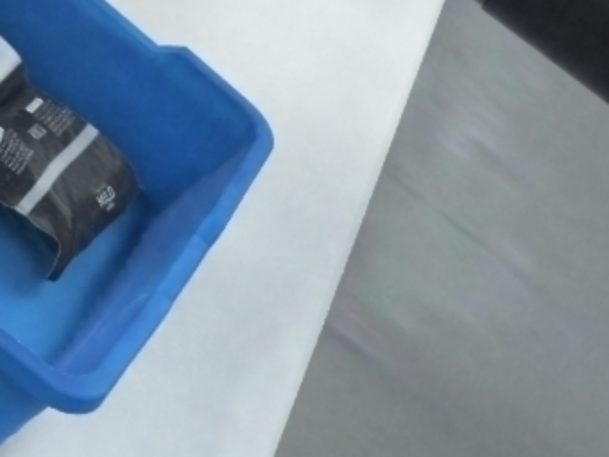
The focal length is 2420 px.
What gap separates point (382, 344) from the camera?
2890mm

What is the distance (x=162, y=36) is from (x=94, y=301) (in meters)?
0.279

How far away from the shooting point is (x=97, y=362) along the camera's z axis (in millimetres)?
1076

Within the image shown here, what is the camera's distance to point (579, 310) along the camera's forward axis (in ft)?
10.697

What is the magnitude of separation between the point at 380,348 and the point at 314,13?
130.1cm

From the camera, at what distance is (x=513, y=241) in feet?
10.757

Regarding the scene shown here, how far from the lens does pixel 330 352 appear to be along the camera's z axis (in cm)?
280.9

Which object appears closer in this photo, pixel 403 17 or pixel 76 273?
pixel 76 273

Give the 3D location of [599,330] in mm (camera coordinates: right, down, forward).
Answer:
(395, 137, 3257)

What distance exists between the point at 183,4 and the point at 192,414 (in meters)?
0.369

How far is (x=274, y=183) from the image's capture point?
143.5 cm

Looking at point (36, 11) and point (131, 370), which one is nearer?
point (131, 370)

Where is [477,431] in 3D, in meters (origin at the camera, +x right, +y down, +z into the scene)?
(0.206, 0.241, 2.892)

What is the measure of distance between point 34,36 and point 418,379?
1.628 metres

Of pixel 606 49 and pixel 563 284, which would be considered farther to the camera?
pixel 563 284

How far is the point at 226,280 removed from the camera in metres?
1.332

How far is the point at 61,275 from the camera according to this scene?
123.7cm
